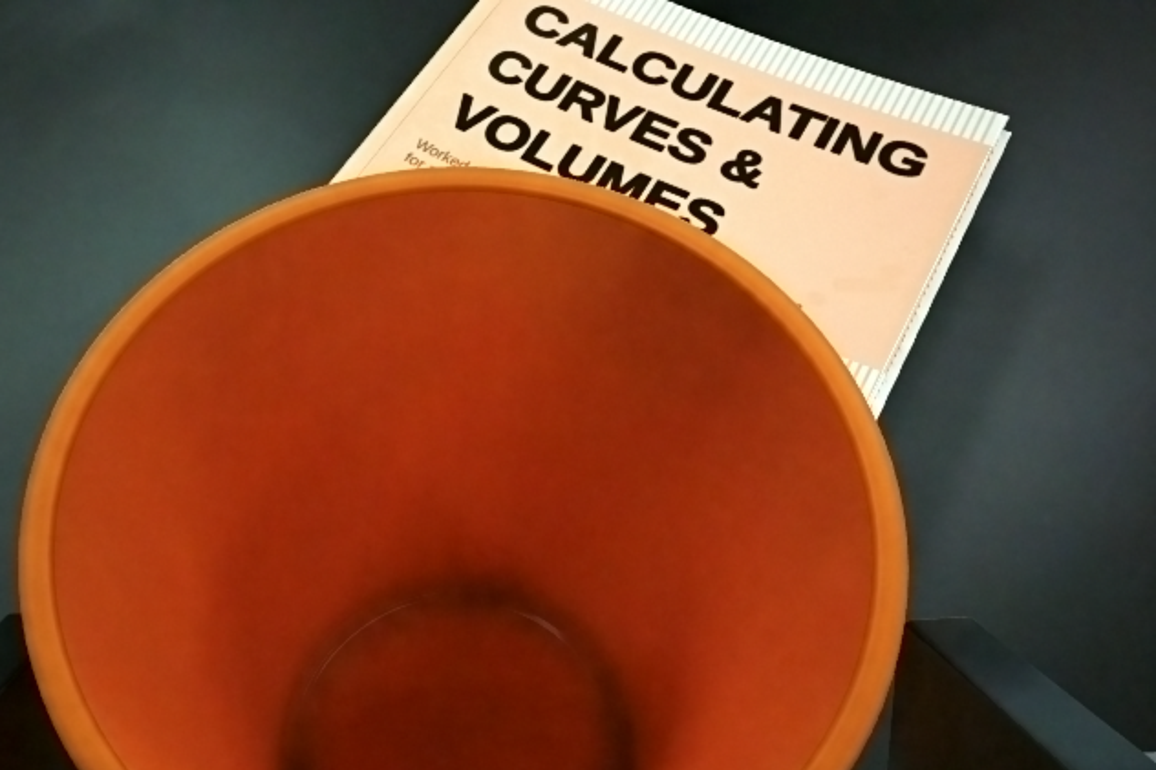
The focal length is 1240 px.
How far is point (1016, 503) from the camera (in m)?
0.390
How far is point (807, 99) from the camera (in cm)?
42.2
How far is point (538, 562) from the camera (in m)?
0.180
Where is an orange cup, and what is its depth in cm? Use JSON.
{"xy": [626, 522], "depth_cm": 16.0}
